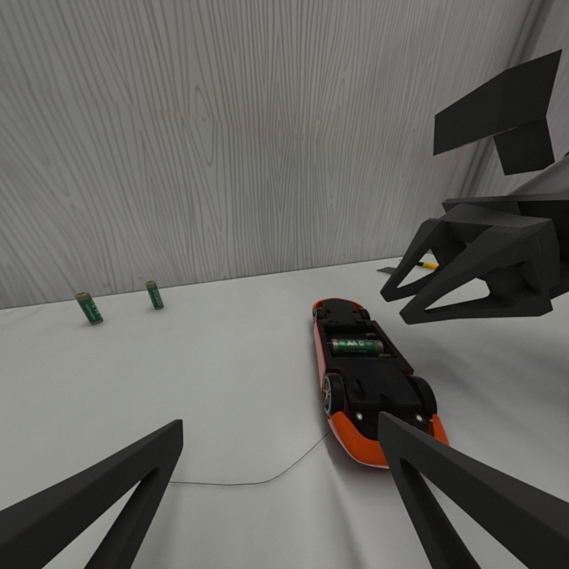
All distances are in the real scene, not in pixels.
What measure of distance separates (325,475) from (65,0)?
571 millimetres

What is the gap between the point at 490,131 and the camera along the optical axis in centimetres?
8.9

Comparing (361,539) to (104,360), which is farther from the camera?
(104,360)

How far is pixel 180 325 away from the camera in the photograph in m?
0.250

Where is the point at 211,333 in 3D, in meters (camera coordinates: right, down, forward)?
(-0.100, 0.067, 0.234)

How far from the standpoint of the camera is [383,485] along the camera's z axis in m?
0.106

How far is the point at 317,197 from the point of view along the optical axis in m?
0.420

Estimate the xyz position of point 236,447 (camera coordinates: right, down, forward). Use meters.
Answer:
(-0.035, 0.117, 0.123)

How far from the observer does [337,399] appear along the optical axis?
4.69 inches

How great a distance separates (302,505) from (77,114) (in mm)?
510

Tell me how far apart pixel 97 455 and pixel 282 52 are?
22.37 inches

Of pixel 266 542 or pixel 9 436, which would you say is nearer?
pixel 266 542

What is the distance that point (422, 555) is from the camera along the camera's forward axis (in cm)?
8.4

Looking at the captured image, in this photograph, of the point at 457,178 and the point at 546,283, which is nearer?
the point at 546,283

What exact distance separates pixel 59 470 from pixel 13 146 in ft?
1.355

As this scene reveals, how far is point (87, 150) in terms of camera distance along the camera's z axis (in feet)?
0.870

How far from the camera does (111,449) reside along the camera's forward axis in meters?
0.122
